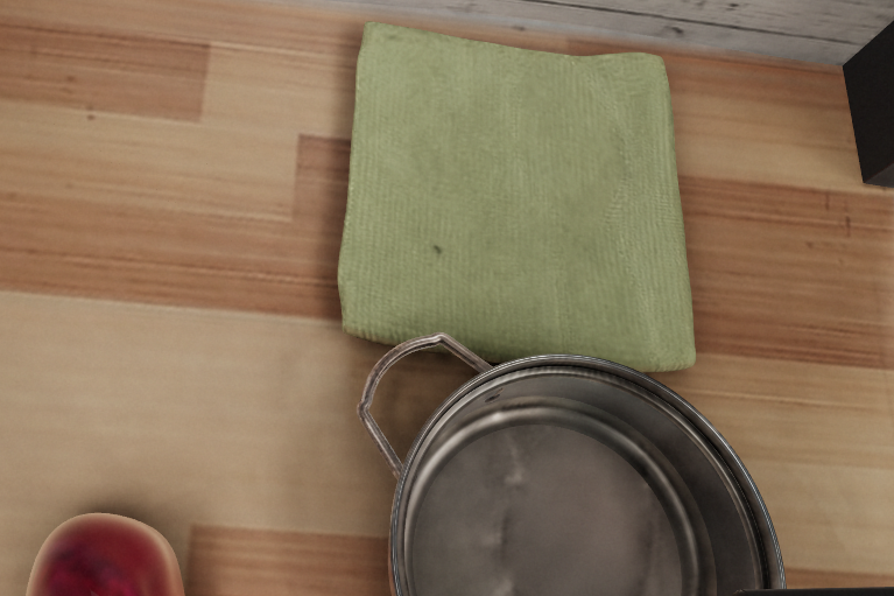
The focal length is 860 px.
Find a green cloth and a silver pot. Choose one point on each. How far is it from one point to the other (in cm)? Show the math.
Green cloth: pixel (527, 163), depth ≈ 26.9 cm
Silver pot: pixel (597, 481), depth ≈ 24.2 cm
Difference in the image plane ≈ 9.4 cm
Depth difference = 26.9 - 24.2 = 2.7 cm
Straight-line distance = √(difference in the image plane² + depth difference²) = √(9.4² + 2.7²) = 9.8 cm
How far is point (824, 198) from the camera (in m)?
0.29
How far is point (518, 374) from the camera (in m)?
0.22
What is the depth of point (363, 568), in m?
0.23
